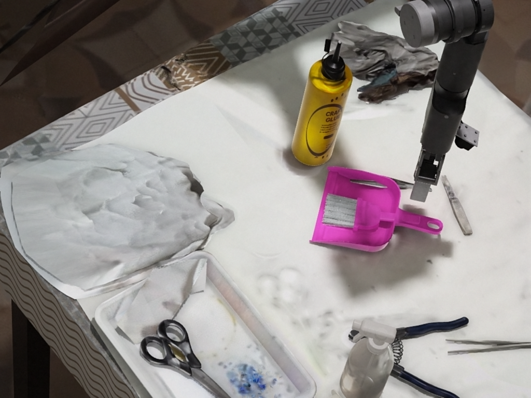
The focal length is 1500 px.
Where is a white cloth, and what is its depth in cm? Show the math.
Position in the image: (95, 203)
Edge pixels: (20, 241), (197, 177)
Size in the image = √((197 - 20)² + (241 - 177)²) = 188 px
True size ≈ 26.2 cm
Distance from the camera = focal length × true size / size in the image = 1500 × 26.2 / 188 = 209.0 cm
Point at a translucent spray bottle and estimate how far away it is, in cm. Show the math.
Position in the image: (359, 367)
Edge pixels: (347, 356), (392, 366)
Size in the image = √((392 - 347)² + (366 - 356)²) = 46 px
True size ≈ 5.9 cm
Distance from the camera = focal length × true size / size in the image = 1500 × 5.9 / 46 = 192.4 cm
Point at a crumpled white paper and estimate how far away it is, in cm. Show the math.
Position in the image: (170, 288)
Edge pixels: (123, 331), (201, 258)
Size in the image = √((201 - 123)² + (331 - 258)²) = 107 px
True size ≈ 14.8 cm
Distance from the camera = focal length × true size / size in the image = 1500 × 14.8 / 107 = 207.5 cm
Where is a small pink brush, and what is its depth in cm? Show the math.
Position in the image: (346, 210)
Edge pixels: (324, 207), (393, 221)
Size in the image = √((393 - 324)² + (221 - 207)²) = 70 px
True size ≈ 10.0 cm
Distance from the camera = focal length × true size / size in the image = 1500 × 10.0 / 70 = 214.3 cm
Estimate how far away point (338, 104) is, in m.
2.077
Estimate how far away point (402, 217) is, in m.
2.136
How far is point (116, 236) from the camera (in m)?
2.052
